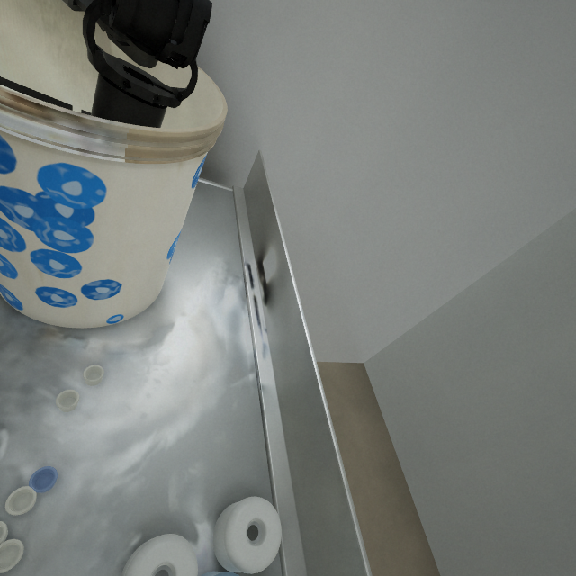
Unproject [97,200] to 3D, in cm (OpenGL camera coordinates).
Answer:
(-15.0, 6.9, -23.6)

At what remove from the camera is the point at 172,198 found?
28.3cm

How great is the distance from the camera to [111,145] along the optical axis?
0.200 meters

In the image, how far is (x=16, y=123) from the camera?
0.182 meters

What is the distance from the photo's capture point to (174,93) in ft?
0.942

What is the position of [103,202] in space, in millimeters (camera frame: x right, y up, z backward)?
(-148, 68, -240)

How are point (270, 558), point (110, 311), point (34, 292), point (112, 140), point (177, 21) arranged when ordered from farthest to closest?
point (110, 311) > point (34, 292) > point (270, 558) > point (177, 21) > point (112, 140)

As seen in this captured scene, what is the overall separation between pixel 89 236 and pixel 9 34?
21.2 centimetres

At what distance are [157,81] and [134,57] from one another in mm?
27

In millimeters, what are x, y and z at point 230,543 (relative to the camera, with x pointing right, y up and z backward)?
(-52, -231, -271)

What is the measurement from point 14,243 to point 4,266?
0.052 m

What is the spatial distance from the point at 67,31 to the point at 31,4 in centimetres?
3.0

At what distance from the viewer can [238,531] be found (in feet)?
0.910

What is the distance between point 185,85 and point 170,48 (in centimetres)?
10.4

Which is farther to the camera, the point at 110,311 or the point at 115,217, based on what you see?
the point at 110,311

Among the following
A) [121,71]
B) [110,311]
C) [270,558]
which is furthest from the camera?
[110,311]

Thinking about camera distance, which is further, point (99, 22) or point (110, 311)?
point (110, 311)

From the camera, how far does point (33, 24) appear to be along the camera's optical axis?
288mm

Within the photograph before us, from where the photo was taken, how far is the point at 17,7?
27.4 cm

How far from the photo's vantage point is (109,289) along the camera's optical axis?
0.329m

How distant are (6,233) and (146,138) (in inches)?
6.16

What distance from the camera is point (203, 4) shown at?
9.13 inches
